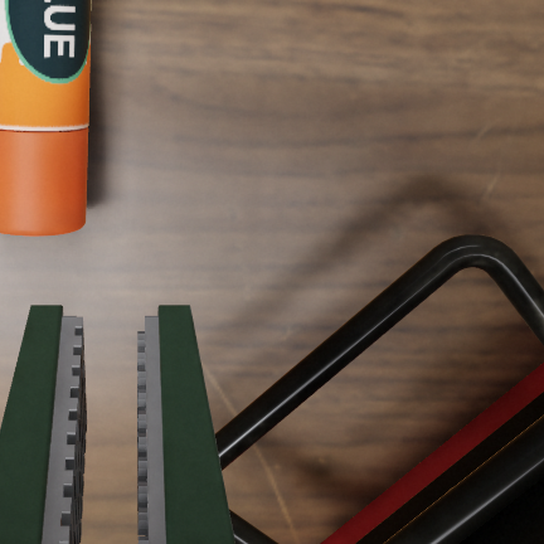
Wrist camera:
> What distance along the pointing axis separates the jaws from the spot at pixel column 535, row 465 in mm?
It's 52 mm.
> What distance along the pointing axis separates the jaws from the spot at pixel column 509, row 391 in mm?
It's 95 mm.
> What distance along the pointing axis separates the jaws from the spot at pixel column 388, row 62 in mm?
It's 129 mm.
> Does the spot at pixel column 388, row 62 lie left or right of the jaws?
That's right.
> side-to-side offset of the spot at pixel column 535, row 465 from fingertips
(in mm)
100 mm right, more or less.
> to reach the spot at pixel column 509, row 391 do the jaws go right?
yes
